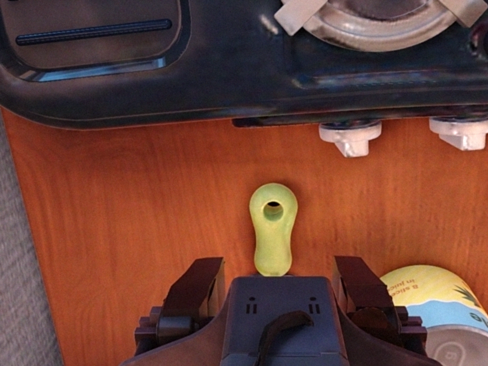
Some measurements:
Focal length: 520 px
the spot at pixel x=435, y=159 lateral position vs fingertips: Right 76 mm
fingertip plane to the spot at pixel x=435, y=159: 46 mm
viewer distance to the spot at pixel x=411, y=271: 262 mm
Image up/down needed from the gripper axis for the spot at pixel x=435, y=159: Up
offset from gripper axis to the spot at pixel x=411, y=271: Right 68 mm, down 19 mm
